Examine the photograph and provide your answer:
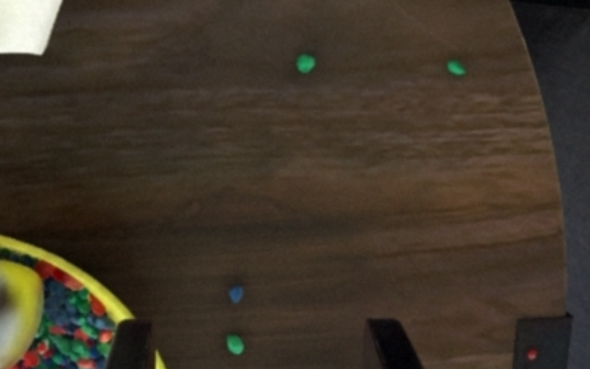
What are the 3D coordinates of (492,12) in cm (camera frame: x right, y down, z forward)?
(8.6, -7.5, 36.3)

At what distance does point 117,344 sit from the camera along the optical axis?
0.142 meters

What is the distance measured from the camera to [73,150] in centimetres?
34.7

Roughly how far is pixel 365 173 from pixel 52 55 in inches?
5.79

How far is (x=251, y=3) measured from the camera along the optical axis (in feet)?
1.123

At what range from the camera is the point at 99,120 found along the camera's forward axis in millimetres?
345

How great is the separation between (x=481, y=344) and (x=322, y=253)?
9.4 centimetres

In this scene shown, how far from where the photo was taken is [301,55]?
35.1cm

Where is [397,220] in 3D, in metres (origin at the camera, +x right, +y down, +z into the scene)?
(0.046, 0.016, 0.385)

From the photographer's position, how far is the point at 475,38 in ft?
1.199

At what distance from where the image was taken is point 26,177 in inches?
13.63

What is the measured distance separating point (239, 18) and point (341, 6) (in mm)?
44

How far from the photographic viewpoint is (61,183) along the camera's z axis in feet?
1.148

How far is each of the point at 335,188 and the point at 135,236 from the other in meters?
0.092

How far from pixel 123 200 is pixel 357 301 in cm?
12.0

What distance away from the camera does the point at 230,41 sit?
0.345 m

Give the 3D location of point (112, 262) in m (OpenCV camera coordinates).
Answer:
(-0.082, 0.035, 0.365)

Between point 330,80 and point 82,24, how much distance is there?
4.29 inches
